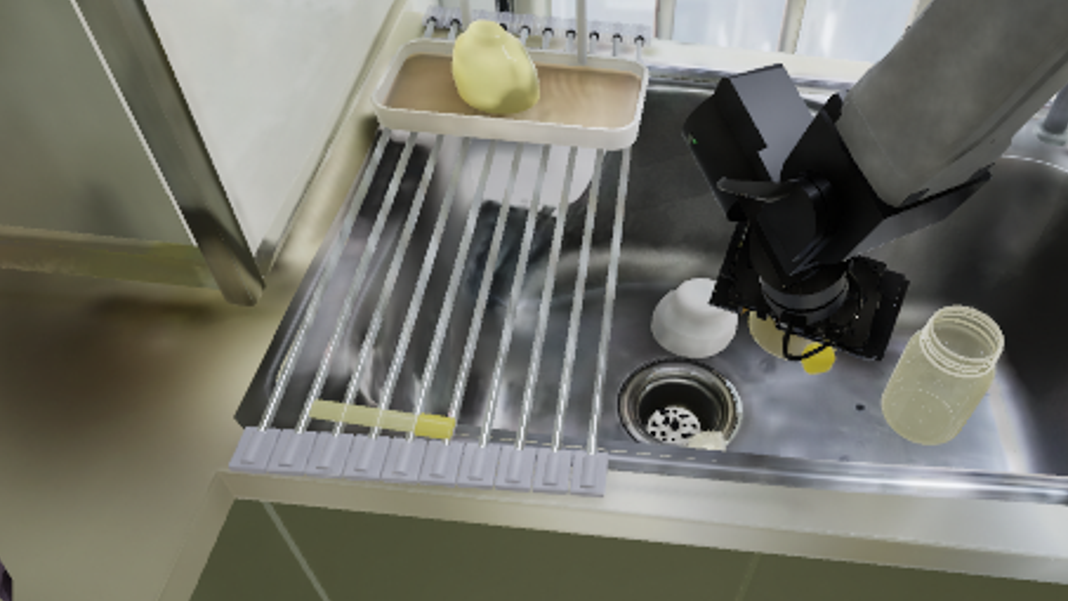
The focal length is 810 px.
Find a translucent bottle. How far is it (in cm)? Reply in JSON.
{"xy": [953, 361], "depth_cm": 63.9}
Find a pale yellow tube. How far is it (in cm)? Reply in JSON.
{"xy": [437, 423], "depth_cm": 44.2}
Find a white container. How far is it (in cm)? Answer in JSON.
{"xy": [708, 324], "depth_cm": 73.8}
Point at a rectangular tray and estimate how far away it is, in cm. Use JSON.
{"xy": [590, 114], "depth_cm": 61.6}
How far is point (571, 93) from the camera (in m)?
0.631
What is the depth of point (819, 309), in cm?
49.5
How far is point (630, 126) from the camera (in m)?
0.597
